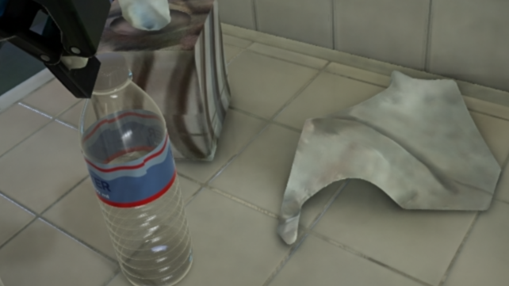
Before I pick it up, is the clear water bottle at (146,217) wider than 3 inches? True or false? False.
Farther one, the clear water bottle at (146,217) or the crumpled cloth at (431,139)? The crumpled cloth.
